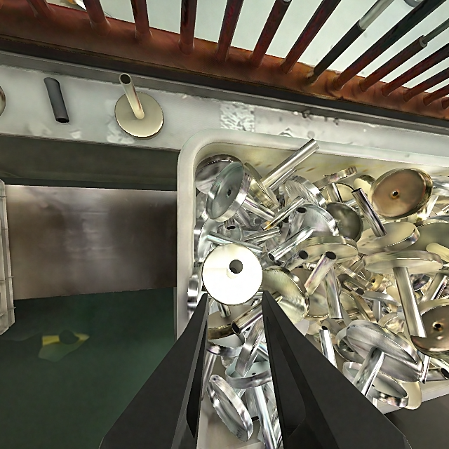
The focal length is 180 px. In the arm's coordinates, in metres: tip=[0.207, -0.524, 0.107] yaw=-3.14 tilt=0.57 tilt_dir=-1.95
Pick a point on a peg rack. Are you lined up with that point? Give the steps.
Peg rack: pixel (158, 46)
Spot straight below the gripper: (215, 268)
Error right in the image ≈ -0.063 m
Error up in the image ≈ 0.281 m
Image right, in the arm's axes = (cos(yaw), sin(yaw)) = (cos(-3.14), sin(-3.14)) = (-1.000, -0.002)
Image up, in the arm's axes = (-sin(yaw), cos(yaw)) = (0.002, -1.000)
Move = error right × image right + error up × image up = -0.063 × (-1.000, -0.002) + 0.281 × (0.002, -1.000) = (0.064, -0.281) m
Target = tip + move = (0.207, -0.524) + (0.064, -0.281) = (0.271, -0.805) m
Distance to move = √(0.064² + (-0.281)²) = 0.288 m
Lined up (within 0.02 m)? 0.288 ≥ 0.02, so no
